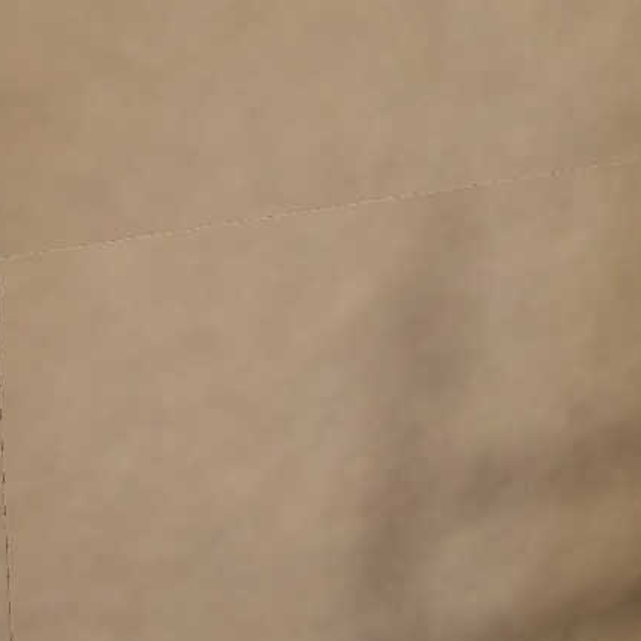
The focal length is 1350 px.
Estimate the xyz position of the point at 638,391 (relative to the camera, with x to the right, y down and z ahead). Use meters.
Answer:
(0.236, 0.053, 0.998)

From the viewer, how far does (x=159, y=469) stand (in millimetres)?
833

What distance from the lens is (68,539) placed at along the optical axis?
831mm

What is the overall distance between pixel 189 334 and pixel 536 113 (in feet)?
0.81

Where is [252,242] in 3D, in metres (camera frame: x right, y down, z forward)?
(-0.039, -0.045, 0.772)

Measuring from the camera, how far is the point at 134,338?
2.535ft

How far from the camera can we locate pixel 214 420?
0.83 m

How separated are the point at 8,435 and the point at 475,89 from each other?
33.3cm

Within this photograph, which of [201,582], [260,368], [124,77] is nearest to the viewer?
[124,77]

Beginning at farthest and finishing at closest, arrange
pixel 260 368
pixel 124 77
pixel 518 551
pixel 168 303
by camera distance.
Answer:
1. pixel 518 551
2. pixel 260 368
3. pixel 168 303
4. pixel 124 77

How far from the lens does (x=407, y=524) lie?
3.156 ft

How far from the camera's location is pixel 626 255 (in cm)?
91.5

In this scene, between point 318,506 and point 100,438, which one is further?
point 318,506

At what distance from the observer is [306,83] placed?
731mm

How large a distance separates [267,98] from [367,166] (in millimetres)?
83

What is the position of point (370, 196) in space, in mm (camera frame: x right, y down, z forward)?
(29, -73, 792)

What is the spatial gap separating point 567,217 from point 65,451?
0.35 m

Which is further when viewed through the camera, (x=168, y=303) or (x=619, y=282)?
(x=619, y=282)

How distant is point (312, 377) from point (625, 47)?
0.922ft

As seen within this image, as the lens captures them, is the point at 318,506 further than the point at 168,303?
Yes

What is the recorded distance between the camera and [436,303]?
2.826 feet

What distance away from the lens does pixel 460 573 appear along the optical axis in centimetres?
101.9

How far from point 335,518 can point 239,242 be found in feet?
0.80
